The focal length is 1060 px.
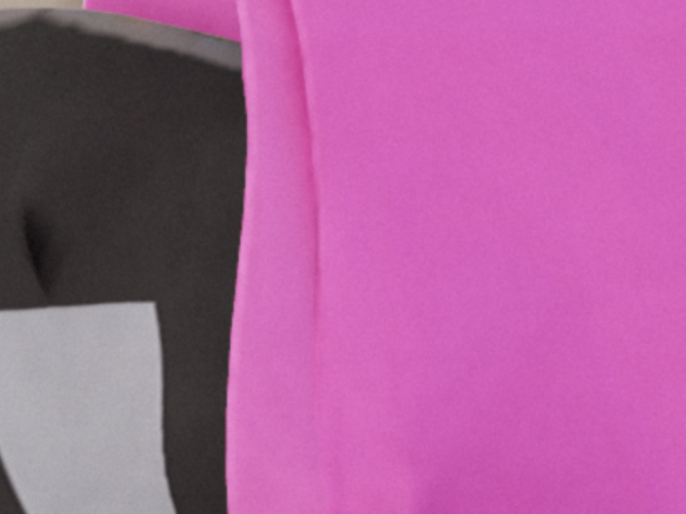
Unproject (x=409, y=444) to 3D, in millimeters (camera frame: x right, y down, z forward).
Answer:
(8, 22, 120)

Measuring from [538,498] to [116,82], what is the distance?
0.10 metres

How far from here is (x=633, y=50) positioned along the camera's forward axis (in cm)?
13.0

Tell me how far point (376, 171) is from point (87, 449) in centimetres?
9.9

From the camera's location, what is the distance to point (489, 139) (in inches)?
4.90

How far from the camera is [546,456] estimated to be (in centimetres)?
13.4

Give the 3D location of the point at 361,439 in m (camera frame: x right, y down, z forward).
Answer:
(0.002, 0.021, 0.119)

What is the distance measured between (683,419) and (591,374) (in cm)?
1.9

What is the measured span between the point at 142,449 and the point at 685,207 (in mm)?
106

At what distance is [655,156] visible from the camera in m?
0.13

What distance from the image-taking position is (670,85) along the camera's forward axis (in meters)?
0.13

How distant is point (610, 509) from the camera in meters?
0.14

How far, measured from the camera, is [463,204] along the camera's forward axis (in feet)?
0.41

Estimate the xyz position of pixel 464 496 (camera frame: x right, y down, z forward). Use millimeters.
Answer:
(15, 29, 124)

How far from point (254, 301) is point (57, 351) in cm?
8.5

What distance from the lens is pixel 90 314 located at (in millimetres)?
191

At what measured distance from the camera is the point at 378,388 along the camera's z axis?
0.395 feet
